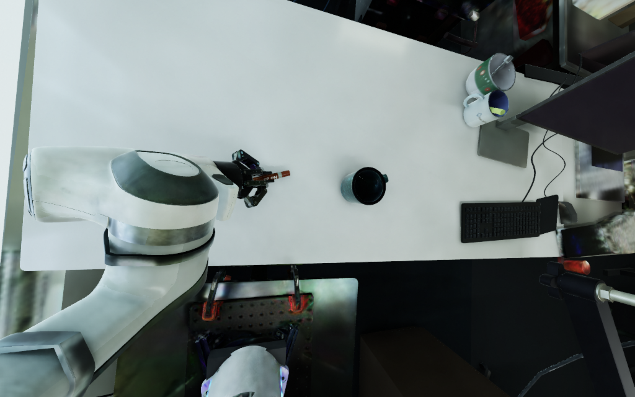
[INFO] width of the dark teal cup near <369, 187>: 12.7 centimetres
